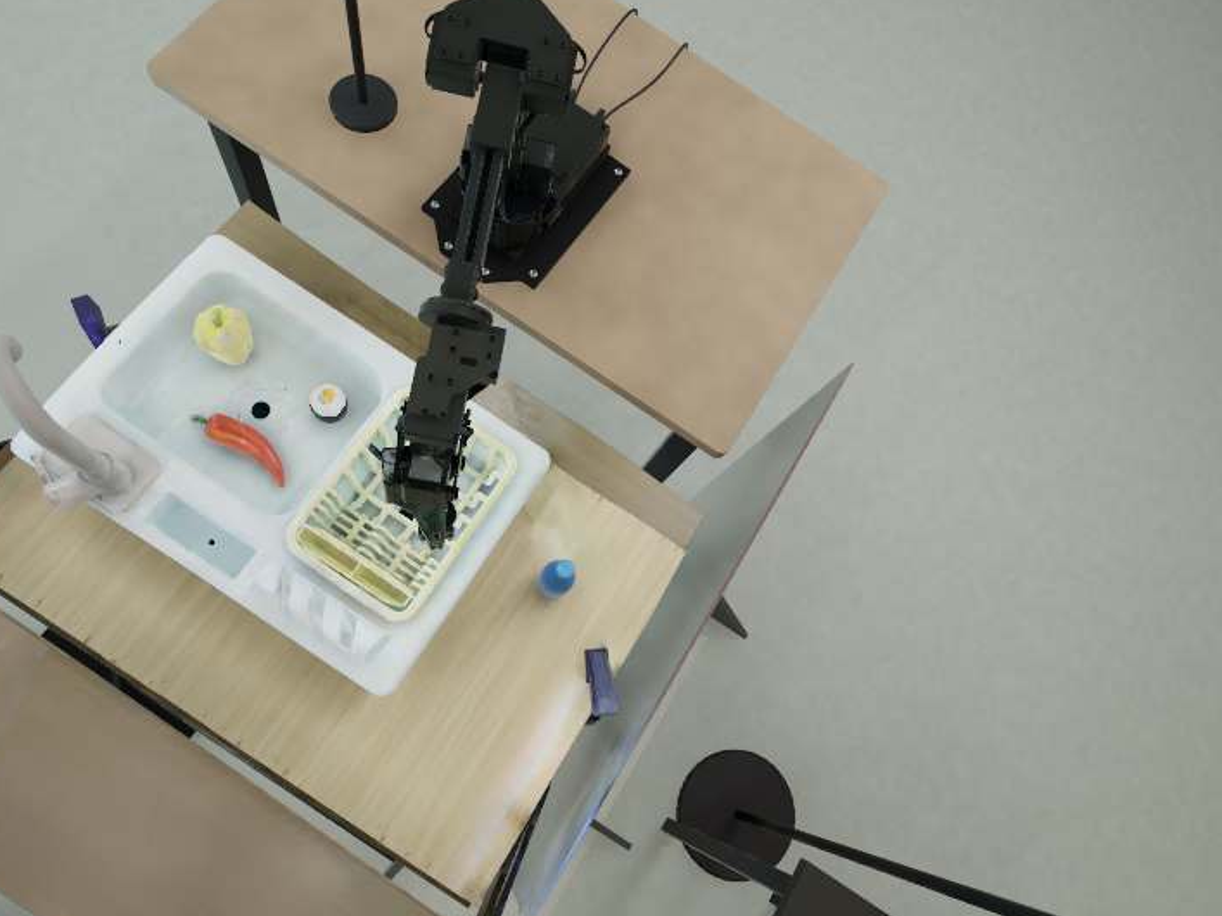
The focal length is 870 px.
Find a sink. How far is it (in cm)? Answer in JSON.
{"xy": [197, 488], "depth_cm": 75.3}
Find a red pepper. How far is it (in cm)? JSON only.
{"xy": [248, 445], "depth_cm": 80.8}
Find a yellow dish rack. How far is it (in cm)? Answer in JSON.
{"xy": [336, 553], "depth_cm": 78.9}
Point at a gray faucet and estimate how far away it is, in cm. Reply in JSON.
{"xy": [92, 464], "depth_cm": 66.9}
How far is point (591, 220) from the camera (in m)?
1.022
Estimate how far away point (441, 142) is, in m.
1.014
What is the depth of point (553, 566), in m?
0.796
